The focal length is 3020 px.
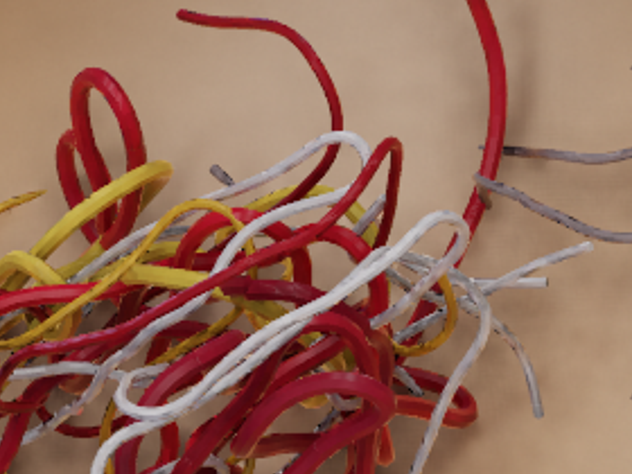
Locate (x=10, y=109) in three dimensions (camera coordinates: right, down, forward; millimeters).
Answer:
(-55, -23, 543)

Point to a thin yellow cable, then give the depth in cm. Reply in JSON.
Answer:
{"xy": [147, 244], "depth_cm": 44.7}

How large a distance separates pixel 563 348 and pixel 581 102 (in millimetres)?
51

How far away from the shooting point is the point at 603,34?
21.13 inches

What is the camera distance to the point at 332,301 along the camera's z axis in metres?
0.41

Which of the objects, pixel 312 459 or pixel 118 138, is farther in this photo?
pixel 118 138

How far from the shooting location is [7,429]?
1.501ft

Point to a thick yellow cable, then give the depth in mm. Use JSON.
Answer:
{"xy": [154, 174], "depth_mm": 476}

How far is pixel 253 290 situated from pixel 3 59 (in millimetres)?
126

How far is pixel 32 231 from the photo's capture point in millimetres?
527

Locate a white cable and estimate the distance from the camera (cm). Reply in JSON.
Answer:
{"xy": [226, 364], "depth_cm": 40.7}

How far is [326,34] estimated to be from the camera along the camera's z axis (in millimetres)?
544

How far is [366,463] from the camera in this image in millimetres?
440

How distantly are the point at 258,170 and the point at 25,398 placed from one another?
8.7 centimetres

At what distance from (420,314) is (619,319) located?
0.109 feet

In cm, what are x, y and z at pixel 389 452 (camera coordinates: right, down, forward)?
(1.1, 3.4, 47.1)

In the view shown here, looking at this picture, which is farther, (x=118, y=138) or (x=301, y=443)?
(x=118, y=138)

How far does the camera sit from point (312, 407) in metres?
0.48

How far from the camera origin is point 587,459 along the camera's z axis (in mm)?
489
